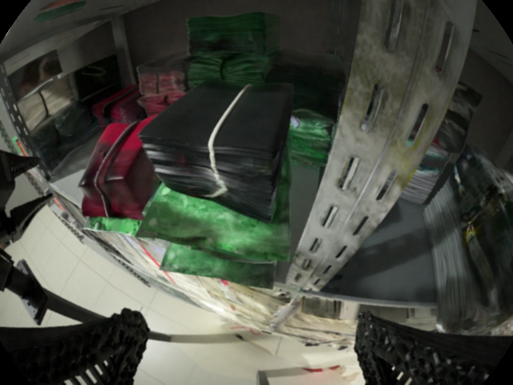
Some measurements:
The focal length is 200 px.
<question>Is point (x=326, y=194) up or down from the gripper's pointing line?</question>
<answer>You'd move up.</answer>
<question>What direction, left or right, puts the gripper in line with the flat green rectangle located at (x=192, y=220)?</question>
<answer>Hmm, left.</answer>
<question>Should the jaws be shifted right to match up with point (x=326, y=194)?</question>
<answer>yes</answer>
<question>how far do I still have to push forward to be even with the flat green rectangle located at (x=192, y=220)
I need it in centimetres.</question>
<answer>Looks like 18.6 centimetres.</answer>
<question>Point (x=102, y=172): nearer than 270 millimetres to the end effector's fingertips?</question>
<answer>no</answer>
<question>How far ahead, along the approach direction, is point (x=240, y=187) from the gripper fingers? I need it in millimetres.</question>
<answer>Roughly 170 millimetres ahead of the tips.</answer>
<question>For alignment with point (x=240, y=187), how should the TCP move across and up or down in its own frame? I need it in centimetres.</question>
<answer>Move the gripper 1.5 centimetres to the left and 4.7 centimetres up.</answer>
